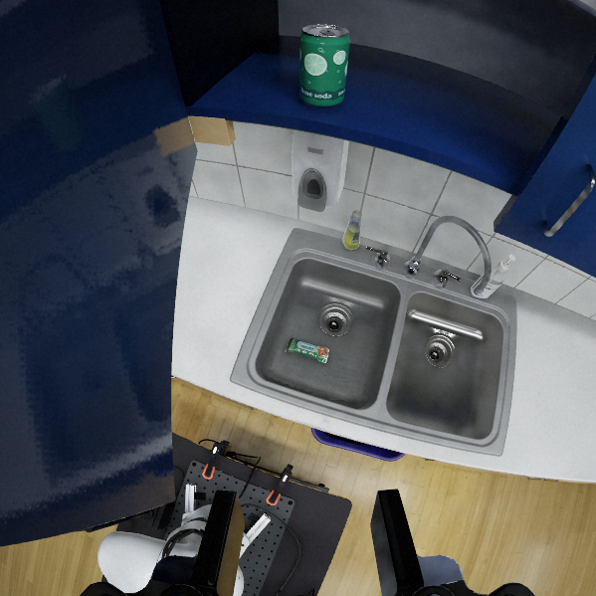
farther from camera: the green soda can at (x=320, y=92) or the wall-mounted dispenser at (x=313, y=201)?
wall-mounted dispenser
The wall-mounted dispenser at (x=313, y=201) to the green snack packet at (x=315, y=351), how far in inches? Leave out the unit.
18.0
When you look at this picture and think about how far things are from the camera, which would you say is nearer, the green snack packet at (x=315, y=351) or the point at (x=502, y=146)?
point at (x=502, y=146)
Tell me the distance from the viewpoint to the faucet spout at (x=435, y=224). Give it in inches. Leave out the unit.
30.4
How far does the camera sit from the point at (x=225, y=308) in inches? Leave out the unit.
37.4
